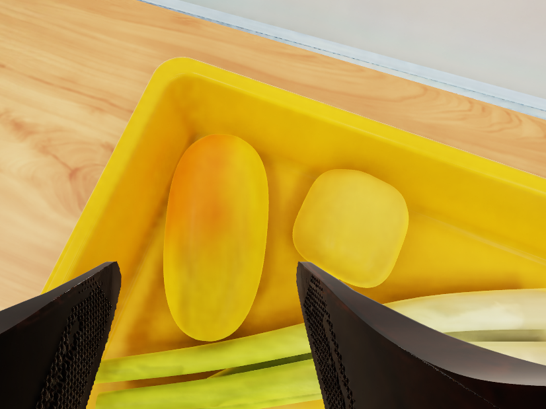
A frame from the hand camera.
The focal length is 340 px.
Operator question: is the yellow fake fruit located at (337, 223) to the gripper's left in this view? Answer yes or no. no
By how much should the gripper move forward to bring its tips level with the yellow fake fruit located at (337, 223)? Still 0.043 m.
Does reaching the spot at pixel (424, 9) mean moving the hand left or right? That's right.
